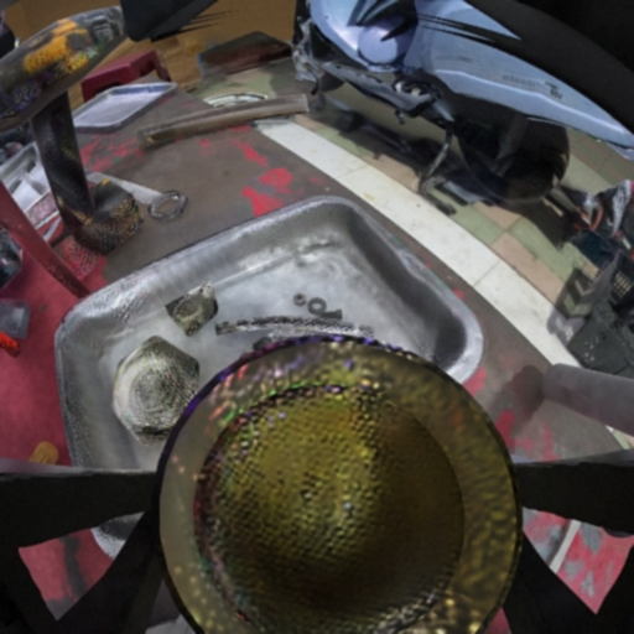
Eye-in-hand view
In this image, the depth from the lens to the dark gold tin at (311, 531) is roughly 7.2 centimetres.
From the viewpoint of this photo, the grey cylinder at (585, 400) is 15.3 centimetres away.
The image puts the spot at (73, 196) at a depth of 23.8 centimetres.
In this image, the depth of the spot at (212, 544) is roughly 6.9 centimetres.
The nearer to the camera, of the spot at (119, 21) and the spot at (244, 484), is the spot at (244, 484).
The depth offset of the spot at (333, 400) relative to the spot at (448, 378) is 2.2 centimetres.
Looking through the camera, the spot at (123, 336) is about 25.2 centimetres away.
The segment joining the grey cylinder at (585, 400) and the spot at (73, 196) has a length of 43.8 centimetres.
